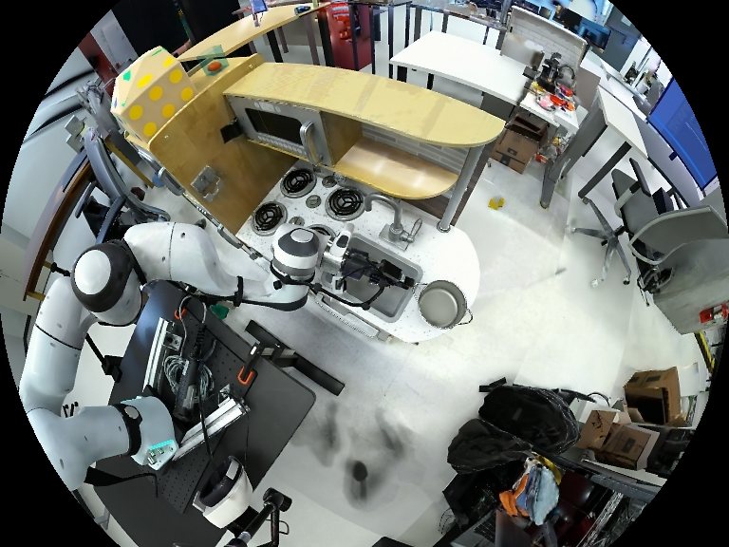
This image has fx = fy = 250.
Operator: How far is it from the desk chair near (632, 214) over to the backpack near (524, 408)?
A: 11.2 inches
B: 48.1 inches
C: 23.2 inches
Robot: B
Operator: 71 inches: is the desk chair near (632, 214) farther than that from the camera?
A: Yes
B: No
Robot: B
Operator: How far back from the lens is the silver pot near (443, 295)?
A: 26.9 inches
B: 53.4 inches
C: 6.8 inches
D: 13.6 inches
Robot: A
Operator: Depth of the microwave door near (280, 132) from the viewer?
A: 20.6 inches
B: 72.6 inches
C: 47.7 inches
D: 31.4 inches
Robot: A
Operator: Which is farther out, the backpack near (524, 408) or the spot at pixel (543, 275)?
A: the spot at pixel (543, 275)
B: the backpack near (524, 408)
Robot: A
